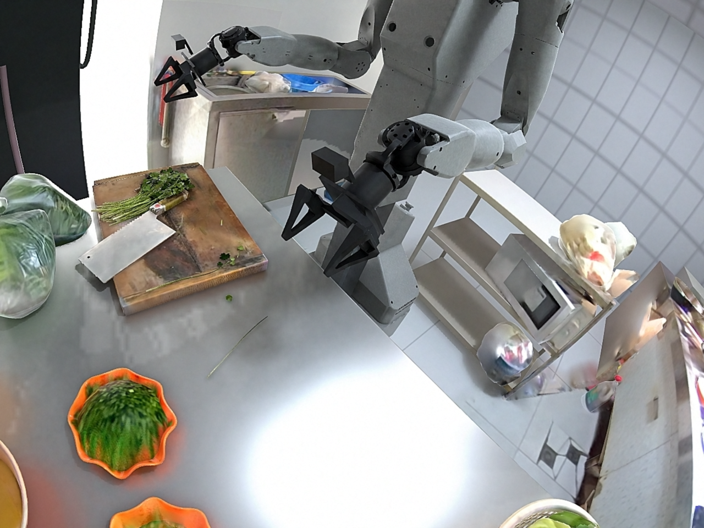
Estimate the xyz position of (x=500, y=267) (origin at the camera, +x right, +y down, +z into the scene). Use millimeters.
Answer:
(707, 14, 1540)

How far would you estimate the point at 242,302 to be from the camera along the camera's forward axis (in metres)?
0.620

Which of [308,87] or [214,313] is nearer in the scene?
[214,313]

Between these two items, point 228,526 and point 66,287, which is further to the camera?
point 66,287

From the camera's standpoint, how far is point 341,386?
562mm

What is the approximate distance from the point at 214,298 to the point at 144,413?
27.2 centimetres

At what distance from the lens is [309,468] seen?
439mm

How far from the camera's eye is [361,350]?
2.066ft

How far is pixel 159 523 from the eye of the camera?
0.977ft

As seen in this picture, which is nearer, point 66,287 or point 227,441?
point 227,441

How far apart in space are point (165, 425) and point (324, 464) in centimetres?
23.7

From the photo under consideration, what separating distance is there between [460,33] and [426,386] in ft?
2.590

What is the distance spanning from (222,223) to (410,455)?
59.7 cm

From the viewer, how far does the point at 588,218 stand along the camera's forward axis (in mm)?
1172

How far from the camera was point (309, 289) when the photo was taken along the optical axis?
701mm

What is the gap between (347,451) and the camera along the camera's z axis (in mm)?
478

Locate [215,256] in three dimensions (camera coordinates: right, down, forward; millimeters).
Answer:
(-270, -16, 643)
